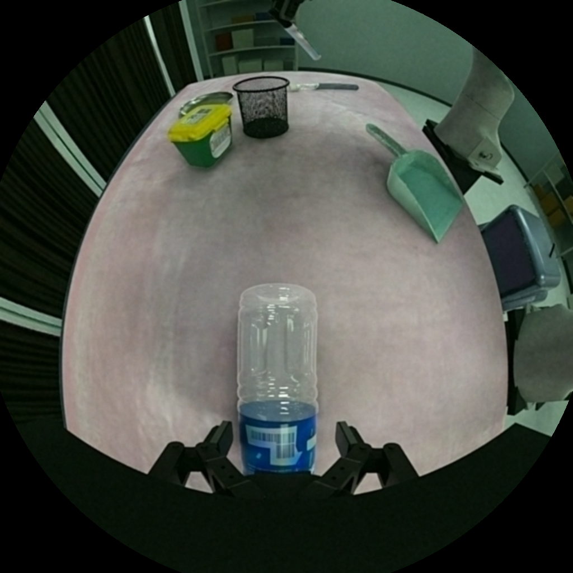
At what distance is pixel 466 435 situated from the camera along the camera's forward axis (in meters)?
0.151

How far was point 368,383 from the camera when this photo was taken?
18.3 cm

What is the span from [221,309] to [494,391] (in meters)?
0.388

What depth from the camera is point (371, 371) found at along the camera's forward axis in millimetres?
187

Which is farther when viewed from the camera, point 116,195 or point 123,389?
point 116,195

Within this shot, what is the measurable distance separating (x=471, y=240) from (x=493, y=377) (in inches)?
8.35

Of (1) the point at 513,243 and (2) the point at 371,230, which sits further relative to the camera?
(1) the point at 513,243

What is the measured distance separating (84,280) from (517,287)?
821 mm

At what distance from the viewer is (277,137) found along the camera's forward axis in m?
0.294

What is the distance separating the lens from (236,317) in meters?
0.205

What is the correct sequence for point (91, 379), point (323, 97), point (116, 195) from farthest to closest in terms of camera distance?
1. point (323, 97)
2. point (116, 195)
3. point (91, 379)

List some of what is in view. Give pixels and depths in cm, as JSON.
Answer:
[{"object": "black pen holder", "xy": [261, 134], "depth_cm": 28.3}, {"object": "yellow lidded box", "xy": [212, 147], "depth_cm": 23.9}, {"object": "green dustpan", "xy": [429, 178], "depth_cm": 26.9}, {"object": "clear plastic bottle", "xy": [279, 400], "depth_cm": 12.5}, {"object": "test tube", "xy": [316, 85], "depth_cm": 36.3}]

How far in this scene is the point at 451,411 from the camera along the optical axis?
0.166 m

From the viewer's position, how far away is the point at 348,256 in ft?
0.736

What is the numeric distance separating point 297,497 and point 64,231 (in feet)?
2.614

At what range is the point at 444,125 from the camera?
282mm

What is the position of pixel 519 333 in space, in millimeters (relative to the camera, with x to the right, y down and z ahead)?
(359, 73, 173)

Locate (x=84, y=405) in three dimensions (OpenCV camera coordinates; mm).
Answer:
(-278, 164, 158)
